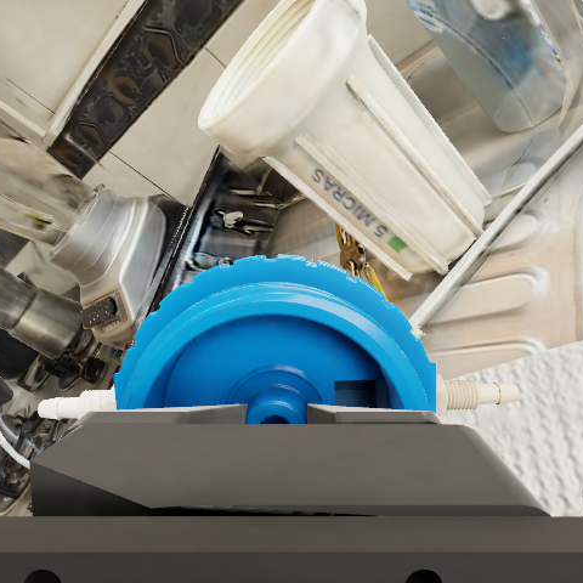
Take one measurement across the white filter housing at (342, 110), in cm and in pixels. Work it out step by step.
Actual size ~ 19.6 cm
Edge pixels: (247, 40), (484, 214)
Size in pixels = sqrt((484 - 247)**2 + (214 - 40)**2) = 294 px
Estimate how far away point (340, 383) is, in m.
0.174
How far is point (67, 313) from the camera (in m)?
0.846
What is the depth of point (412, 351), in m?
0.149
